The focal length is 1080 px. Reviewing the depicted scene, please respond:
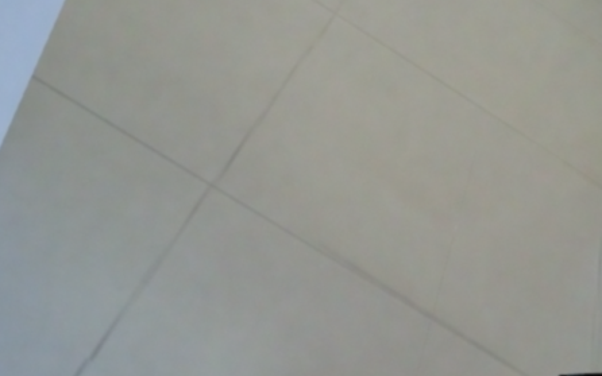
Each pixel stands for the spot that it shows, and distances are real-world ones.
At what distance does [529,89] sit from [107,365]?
1.185m

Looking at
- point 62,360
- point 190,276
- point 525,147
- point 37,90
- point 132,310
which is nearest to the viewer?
point 62,360

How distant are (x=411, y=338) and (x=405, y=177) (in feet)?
1.084

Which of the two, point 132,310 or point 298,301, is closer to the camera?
point 132,310

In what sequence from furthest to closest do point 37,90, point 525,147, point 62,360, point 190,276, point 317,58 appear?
point 525,147, point 317,58, point 37,90, point 190,276, point 62,360

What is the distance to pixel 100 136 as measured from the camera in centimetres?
132.2

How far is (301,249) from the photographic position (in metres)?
1.349

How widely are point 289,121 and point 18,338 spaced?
602 millimetres

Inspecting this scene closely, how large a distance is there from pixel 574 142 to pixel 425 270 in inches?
25.08

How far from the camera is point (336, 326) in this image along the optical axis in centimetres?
127.8

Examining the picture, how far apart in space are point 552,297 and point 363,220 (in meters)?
0.317

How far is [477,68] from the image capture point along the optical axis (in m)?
1.972

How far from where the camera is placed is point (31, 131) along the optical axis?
1.271 metres

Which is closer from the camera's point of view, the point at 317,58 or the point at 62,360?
the point at 62,360

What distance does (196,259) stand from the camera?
1.247 metres

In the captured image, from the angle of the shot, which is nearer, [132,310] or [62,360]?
[62,360]

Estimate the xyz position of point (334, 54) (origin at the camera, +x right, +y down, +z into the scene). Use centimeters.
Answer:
(5.4, -21.6, 174.5)

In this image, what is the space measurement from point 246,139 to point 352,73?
33.4 cm

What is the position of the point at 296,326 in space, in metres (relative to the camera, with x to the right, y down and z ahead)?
(-0.005, 0.160, 1.245)

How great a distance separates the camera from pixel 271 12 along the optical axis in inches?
68.65

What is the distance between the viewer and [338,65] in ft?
5.664

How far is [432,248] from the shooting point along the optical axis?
58.59 inches

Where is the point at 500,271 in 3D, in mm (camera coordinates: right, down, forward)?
(286, 120, 1528)
